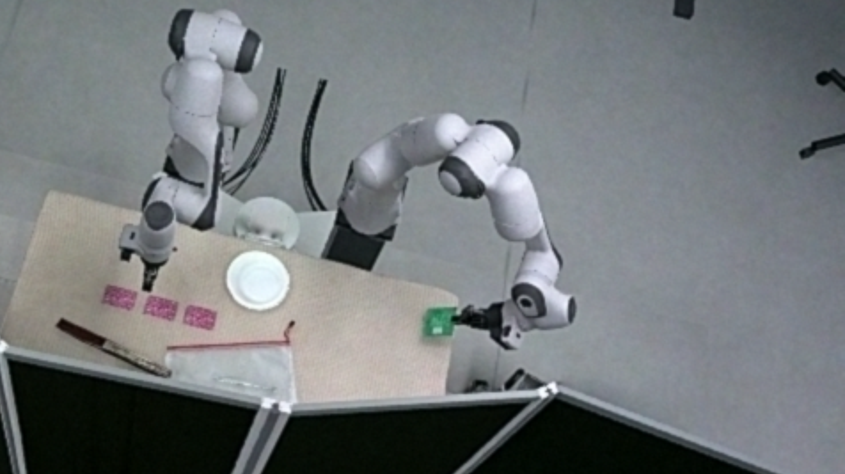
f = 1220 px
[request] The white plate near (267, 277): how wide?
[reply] ~0.17 meters
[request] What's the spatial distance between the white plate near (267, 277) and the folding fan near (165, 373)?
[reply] ~0.40 meters
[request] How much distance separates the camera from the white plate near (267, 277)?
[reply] ~3.33 meters
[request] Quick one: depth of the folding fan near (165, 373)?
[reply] ~3.16 meters
